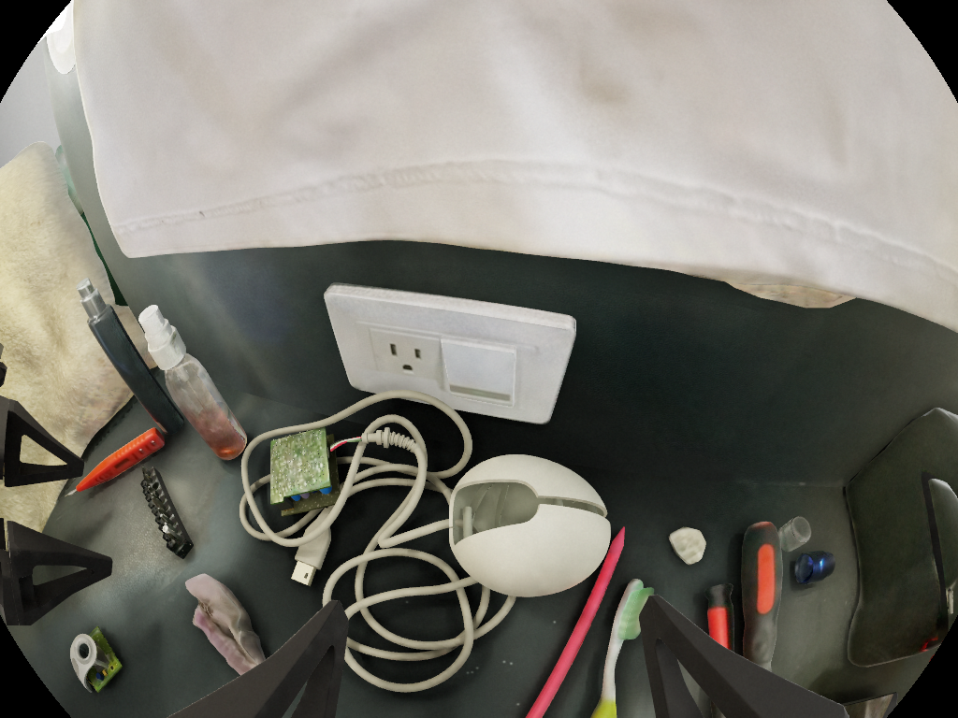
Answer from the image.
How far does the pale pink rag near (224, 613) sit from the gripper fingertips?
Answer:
174 mm.
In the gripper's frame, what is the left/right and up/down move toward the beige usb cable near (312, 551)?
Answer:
104 mm left / 59 mm down.
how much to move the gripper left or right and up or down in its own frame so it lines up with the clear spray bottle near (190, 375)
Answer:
186 mm left / 40 mm up.
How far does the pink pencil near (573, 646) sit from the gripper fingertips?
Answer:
97 mm.
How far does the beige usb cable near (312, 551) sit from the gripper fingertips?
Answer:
141 mm.
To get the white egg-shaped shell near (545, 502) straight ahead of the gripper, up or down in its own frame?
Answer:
Down.
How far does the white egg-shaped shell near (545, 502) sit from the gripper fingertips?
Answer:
122 mm.
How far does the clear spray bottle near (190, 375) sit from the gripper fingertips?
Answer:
218 mm.
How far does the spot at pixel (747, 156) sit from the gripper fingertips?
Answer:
153 mm.
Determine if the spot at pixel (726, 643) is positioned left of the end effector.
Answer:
No.
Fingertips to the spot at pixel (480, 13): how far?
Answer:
167 mm.
